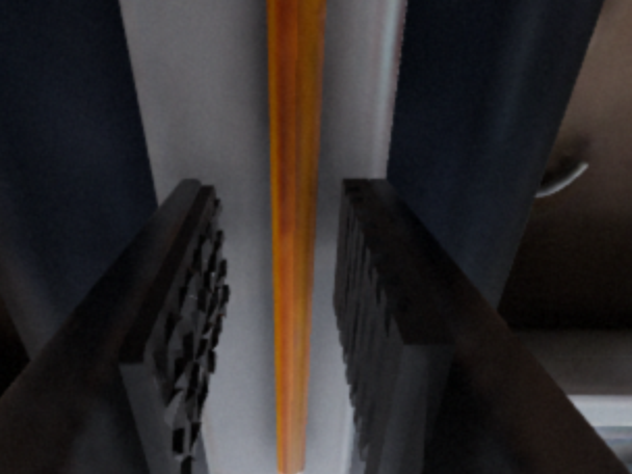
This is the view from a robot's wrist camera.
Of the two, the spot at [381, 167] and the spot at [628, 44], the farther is the spot at [628, 44].
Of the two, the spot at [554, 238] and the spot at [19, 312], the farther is the spot at [554, 238].
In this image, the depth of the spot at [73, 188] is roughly 7 cm.
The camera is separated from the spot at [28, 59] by 6 cm.
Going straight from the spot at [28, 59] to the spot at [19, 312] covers 5 cm.
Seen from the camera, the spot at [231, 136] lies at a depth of 7 cm.
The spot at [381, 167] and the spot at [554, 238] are 9 cm apart.
